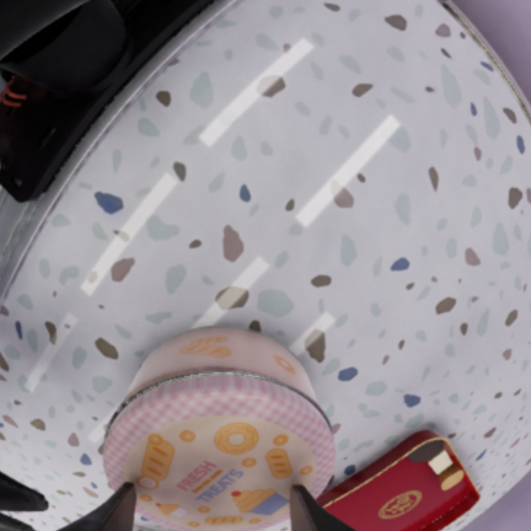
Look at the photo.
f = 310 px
Query: Before grasping point (229,358), what lateral and vertical alignment move is needed (mm)?
Result: 8mm right; 86mm up
Query: Depth of point (229,358) from the viewer (mm)?
Result: ~159mm
